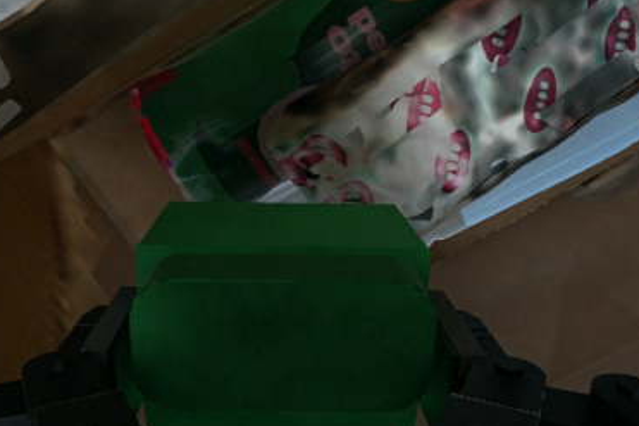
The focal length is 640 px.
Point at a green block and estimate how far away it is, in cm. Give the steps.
Position in the image: (355, 304)
Opposite edges: (129, 325), (437, 328)
Span in pixels = sqrt((437 - 129)**2 + (328 - 325)**2) = 308 px
Actual span ~ 5.8 cm
Depth = focal length * actual span / span in pixels = 640 * 5.8 / 308 = 12.1 cm
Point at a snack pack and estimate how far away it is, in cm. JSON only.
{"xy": [557, 40], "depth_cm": 21.2}
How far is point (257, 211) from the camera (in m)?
0.163
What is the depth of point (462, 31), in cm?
20.7
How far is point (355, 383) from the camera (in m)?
0.125
